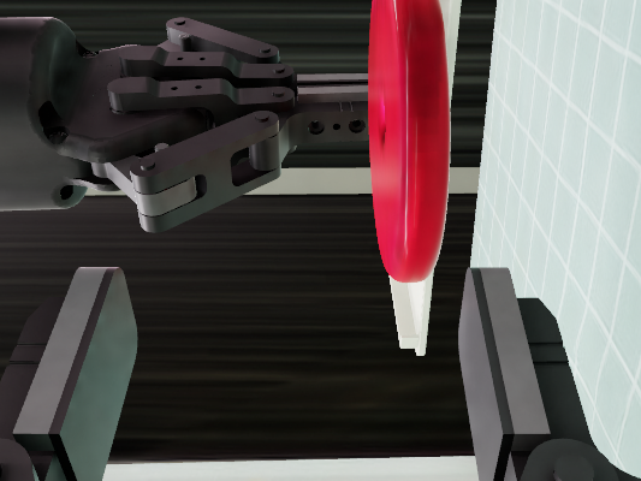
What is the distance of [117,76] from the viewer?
1.059 ft

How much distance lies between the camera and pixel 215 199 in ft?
0.96

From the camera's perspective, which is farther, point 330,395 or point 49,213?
point 49,213

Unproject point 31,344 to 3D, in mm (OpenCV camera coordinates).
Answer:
(-47, 17, 131)

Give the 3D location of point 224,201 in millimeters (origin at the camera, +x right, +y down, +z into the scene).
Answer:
(-35, -14, 295)

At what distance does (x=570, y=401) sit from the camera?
120 mm

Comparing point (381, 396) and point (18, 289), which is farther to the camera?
point (18, 289)

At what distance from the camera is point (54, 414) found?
115mm

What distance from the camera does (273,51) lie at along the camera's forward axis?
1.104ft

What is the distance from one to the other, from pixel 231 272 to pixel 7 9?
23.72 inches

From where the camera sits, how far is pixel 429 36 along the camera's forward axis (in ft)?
0.65

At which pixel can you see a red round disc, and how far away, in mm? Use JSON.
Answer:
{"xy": [409, 251], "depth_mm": 217}

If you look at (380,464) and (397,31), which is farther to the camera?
(380,464)

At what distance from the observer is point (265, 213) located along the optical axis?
1264mm

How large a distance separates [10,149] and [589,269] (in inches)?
12.37

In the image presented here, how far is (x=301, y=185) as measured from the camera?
1.31 m

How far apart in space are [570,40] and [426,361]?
0.54m

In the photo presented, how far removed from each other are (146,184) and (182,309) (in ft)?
2.53
